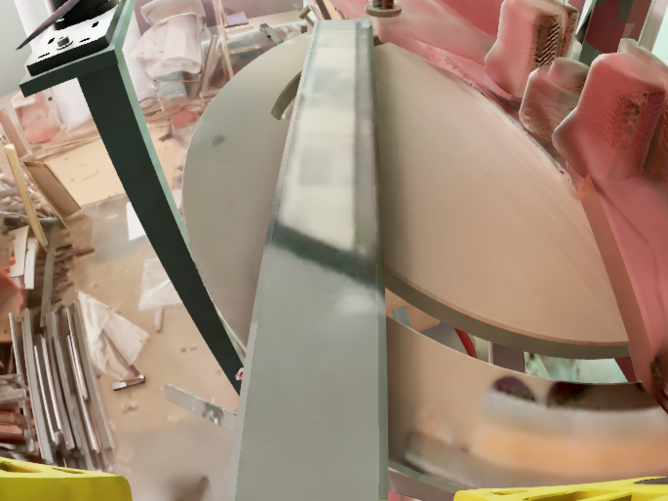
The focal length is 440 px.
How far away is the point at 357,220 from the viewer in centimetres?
13.2

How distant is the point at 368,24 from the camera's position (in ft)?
0.770

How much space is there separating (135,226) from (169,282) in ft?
0.989

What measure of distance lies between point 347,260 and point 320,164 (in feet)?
0.144

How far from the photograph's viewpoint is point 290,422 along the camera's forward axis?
0.093 m

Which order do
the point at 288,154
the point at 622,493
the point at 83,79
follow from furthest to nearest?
the point at 83,79 > the point at 288,154 > the point at 622,493

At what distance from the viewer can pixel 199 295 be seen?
0.624 meters

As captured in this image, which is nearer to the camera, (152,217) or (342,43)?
(342,43)

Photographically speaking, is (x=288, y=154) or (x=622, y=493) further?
(x=288, y=154)

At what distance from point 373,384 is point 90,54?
302 mm

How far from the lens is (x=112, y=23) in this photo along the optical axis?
11.20 inches

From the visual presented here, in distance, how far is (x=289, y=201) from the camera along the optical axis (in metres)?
0.138

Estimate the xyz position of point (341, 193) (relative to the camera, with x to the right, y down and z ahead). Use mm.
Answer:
(2, -18, 140)

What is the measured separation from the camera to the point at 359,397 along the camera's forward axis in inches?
3.80

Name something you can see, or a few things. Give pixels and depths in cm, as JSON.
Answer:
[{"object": "long grey bar", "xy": [328, 328], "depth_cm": 10.8}]

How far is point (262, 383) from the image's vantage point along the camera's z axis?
0.326 ft

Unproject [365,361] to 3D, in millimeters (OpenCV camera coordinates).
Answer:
(7, 27, 102)

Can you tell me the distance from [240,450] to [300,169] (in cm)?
9.5
